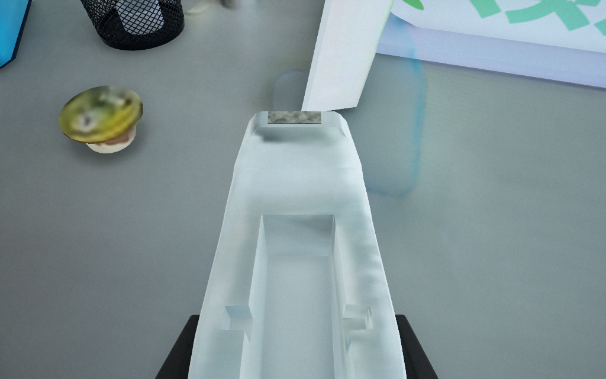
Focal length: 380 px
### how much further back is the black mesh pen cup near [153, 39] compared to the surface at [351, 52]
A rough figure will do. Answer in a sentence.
Behind the surface at [351, 52], at a greater camera distance, sits the black mesh pen cup near [153, 39], by 9cm.

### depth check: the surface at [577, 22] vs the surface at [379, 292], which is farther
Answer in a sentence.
Comparing the surface at [577, 22] with the surface at [379, 292], the object at greater depth is the surface at [577, 22].

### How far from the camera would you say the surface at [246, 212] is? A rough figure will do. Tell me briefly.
The surface at [246, 212] sits 12cm from the camera.

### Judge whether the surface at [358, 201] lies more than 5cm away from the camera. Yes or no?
Yes.

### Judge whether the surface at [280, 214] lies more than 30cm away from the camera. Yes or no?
No.

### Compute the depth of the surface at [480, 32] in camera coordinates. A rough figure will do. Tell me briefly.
The surface at [480, 32] is at a depth of 31cm.

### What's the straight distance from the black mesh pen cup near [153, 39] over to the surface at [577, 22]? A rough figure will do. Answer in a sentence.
distance from the black mesh pen cup near [153, 39] to the surface at [577, 22] is roughly 33cm

